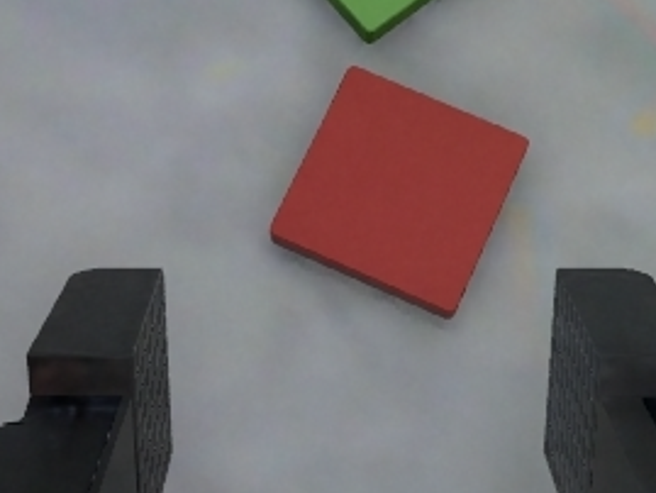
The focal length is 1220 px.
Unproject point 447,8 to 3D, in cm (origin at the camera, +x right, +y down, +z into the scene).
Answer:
(1.6, -3.3, 16.7)

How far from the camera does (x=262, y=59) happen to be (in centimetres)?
16.5

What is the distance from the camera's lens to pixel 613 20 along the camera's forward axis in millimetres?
167

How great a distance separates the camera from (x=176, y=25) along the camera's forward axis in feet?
0.55

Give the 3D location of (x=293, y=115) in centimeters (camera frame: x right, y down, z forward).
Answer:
(-0.5, -1.7, 16.3)

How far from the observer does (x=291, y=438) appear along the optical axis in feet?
0.49

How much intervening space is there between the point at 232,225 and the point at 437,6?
0.04 metres

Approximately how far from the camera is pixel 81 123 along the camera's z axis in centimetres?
16.2

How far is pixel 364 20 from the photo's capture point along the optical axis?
0.532ft

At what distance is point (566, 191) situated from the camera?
16.0 cm

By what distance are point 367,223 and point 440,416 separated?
26 millimetres

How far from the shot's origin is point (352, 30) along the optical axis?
166 millimetres

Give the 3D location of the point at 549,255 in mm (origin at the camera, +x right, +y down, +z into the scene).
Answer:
(29, 1, 157)

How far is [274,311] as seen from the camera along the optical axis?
0.15 metres
